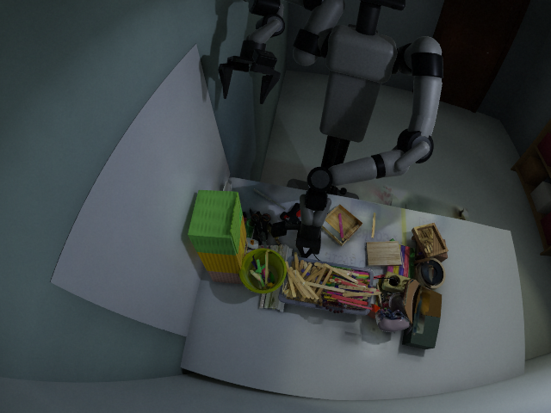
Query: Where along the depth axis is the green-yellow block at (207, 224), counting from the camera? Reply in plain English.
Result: Looks like 59.1 centimeters.
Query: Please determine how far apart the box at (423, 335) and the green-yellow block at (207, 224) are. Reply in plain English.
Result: Just about 66.9 centimeters.
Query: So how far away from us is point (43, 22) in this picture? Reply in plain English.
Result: Close to 13.7 centimeters.
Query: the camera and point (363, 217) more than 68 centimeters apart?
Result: yes
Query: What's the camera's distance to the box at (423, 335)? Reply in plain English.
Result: 62.3 centimeters from the camera.
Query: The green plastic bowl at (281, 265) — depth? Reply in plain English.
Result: 72.0 centimeters or so.
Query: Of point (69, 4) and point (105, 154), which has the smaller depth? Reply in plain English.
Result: Should be point (69, 4).
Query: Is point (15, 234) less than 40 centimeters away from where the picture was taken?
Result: yes
